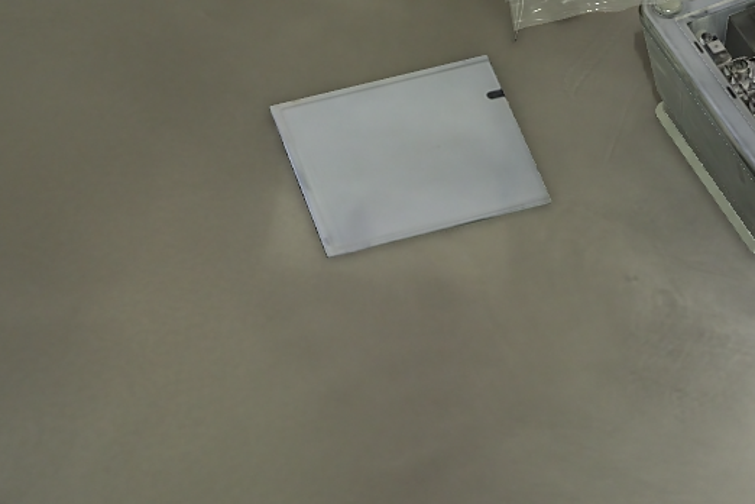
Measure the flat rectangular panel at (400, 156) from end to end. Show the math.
Real span ≈ 20.1 cm
Opposite edges: (298, 182), (519, 128)
Span in the image = sqrt((519 - 298)^2 + (182 - 128)^2) = 228 px
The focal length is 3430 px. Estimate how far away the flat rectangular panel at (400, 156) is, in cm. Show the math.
Distance = focal length * real span / span in the image = 3430 * 20.1 / 228 = 302.4 cm
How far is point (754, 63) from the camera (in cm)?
289.7
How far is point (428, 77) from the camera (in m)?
3.01
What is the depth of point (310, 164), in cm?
295.4
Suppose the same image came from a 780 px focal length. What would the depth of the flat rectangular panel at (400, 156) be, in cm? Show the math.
Distance = focal length * real span / span in the image = 780 * 20.1 / 228 = 68.8 cm
